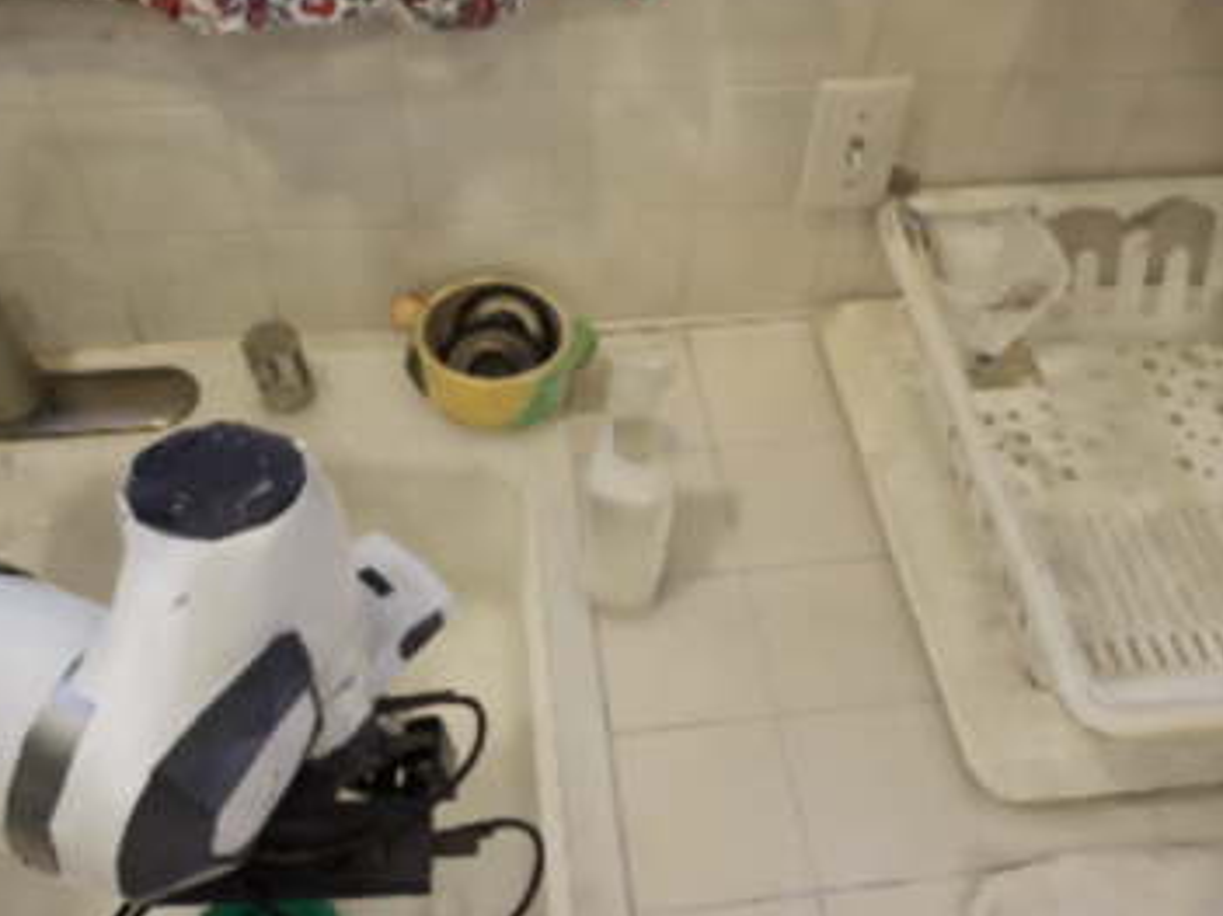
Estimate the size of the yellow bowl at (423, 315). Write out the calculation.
Physical size ≈ 14.3 cm
Opposite edges: (408, 292), (560, 400)
Apparent size = √((560 − 408)² + (400 − 292)²) = 186 px
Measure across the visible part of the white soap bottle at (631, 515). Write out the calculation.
Physical size ≈ 5.3 cm
Opposite edges: (585, 509), (668, 521)
Apparent size = √((668 − 585)² + (521 − 509)²) = 84 px
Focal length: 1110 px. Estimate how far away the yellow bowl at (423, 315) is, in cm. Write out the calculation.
Depth = focal length × physical size ÷ apparent size = 1110 × 14.3 ÷ 186 = 85.3 cm
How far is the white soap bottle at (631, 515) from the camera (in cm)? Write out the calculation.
Depth = focal length × physical size ÷ apparent size = 1110 × 5.3 ÷ 84 = 70.0 cm
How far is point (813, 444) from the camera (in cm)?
87.1
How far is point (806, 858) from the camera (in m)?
0.664
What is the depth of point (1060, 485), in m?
0.816
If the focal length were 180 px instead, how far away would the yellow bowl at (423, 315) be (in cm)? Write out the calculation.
Depth = focal length × physical size ÷ apparent size = 180 × 14.3 ÷ 186 = 13.8 cm
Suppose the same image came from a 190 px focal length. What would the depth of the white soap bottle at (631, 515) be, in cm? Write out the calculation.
Depth = focal length × physical size ÷ apparent size = 190 × 5.3 ÷ 84 = 12.0 cm
